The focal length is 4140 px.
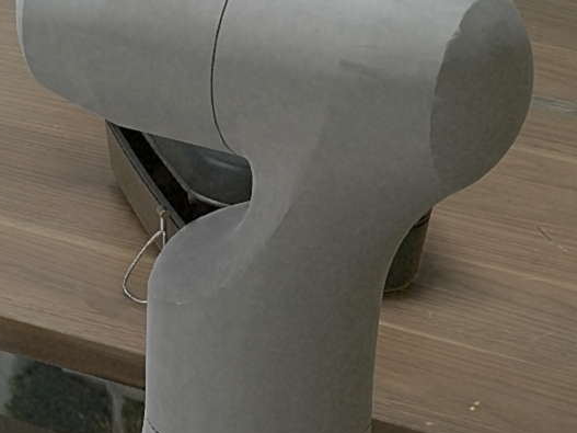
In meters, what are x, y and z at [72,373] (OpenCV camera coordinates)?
(-0.176, 0.128, 3.372)

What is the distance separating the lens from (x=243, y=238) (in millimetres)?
1916

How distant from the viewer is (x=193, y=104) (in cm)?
190.0

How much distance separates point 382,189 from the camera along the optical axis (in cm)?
188.0

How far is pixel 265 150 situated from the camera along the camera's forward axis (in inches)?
74.45

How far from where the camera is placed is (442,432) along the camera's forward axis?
2.334 m

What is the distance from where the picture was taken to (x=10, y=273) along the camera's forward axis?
8.218 ft

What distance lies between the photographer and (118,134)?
2.581 m

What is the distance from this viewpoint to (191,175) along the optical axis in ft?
8.020

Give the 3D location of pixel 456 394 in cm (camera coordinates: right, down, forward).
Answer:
(9.6, 10.2, 237.8)

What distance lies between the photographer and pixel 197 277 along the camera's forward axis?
1.937 meters
